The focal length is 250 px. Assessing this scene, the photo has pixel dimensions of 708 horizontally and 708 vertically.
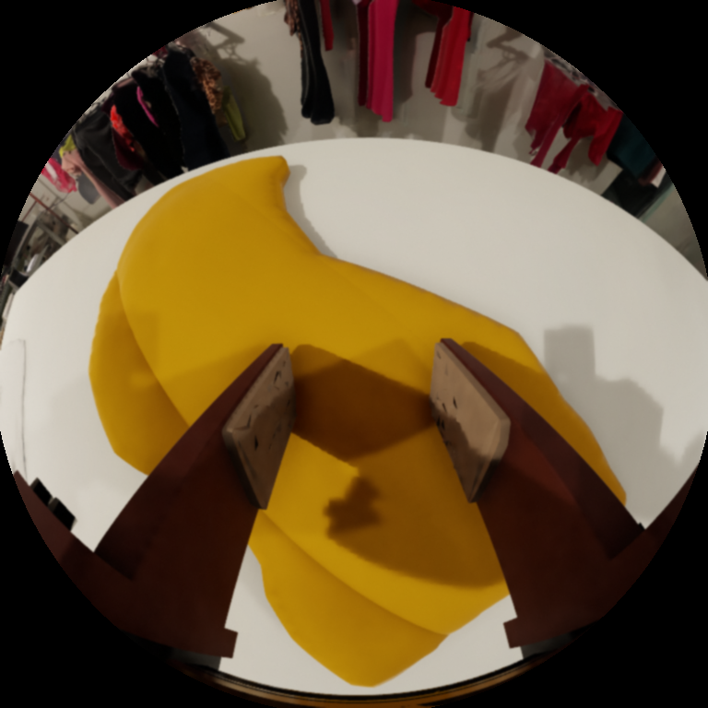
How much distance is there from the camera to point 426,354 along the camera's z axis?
0.081 m

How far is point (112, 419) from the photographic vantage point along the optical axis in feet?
0.211

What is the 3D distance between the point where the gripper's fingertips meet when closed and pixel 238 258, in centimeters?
6.9

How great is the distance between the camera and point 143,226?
97 millimetres

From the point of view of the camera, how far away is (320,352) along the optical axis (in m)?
0.078

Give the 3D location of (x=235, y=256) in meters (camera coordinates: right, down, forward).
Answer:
(-0.048, -0.039, 0.088)

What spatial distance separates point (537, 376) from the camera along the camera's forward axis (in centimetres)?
8.3

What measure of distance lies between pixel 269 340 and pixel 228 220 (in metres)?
0.068

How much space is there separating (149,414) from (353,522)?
0.083 metres

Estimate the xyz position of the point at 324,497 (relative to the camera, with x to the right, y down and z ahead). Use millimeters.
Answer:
(-9, 45, 68)

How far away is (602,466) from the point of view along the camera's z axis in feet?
0.235

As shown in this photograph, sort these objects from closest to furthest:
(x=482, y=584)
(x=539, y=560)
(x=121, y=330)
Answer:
(x=539, y=560), (x=482, y=584), (x=121, y=330)

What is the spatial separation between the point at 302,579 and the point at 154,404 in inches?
3.32

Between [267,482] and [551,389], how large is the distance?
0.359 feet

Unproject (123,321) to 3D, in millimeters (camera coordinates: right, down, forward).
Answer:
(-108, -15, 81)

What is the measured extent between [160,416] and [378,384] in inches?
3.19

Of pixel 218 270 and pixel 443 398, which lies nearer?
pixel 443 398

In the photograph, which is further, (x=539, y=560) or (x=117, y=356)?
(x=117, y=356)

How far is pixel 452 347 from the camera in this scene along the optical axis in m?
0.063

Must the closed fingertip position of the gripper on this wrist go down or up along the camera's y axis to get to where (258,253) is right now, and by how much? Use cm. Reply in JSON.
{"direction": "up", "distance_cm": 4.8}

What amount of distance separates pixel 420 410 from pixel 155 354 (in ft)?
0.324

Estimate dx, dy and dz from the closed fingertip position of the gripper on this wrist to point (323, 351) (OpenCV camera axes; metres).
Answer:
(-0.012, -0.008, 0.004)

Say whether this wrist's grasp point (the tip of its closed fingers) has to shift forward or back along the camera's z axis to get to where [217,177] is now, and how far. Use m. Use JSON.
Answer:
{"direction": "forward", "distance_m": 0.035}

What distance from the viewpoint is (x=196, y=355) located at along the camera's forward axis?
0.248ft

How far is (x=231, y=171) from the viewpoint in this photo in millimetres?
110

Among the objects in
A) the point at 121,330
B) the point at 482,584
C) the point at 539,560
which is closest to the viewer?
the point at 539,560
